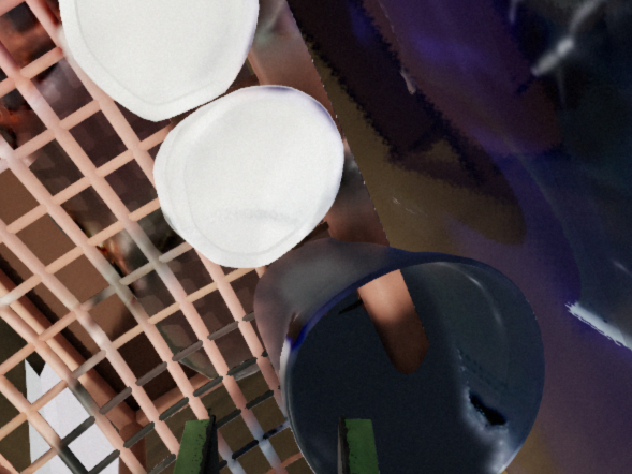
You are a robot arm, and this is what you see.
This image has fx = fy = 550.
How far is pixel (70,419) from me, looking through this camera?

45.0 centimetres

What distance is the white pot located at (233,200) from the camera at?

18.3 centimetres

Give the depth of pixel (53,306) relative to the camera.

35.8 centimetres

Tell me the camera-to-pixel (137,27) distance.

15.9 centimetres

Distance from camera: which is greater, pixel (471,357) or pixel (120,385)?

pixel (120,385)

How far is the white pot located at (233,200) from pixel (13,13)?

10.6 centimetres

